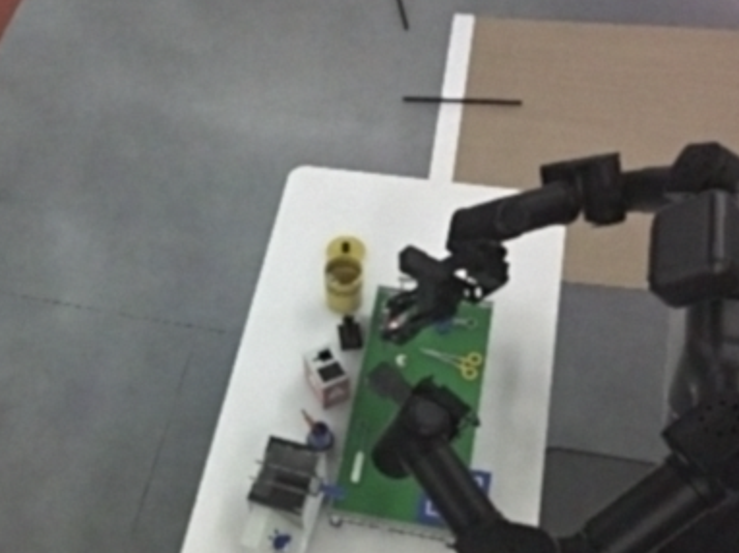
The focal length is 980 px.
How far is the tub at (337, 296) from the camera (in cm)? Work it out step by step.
True size ≈ 13.1 cm
Opposite edges: (343, 253), (343, 315)
Apparent size = 315 - 253 = 62 px
Depth = focal length × true size / apparent size = 980 × 13.1 / 62 = 207.1 cm
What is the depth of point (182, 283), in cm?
320.0
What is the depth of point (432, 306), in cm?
172.8
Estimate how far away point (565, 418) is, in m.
2.802
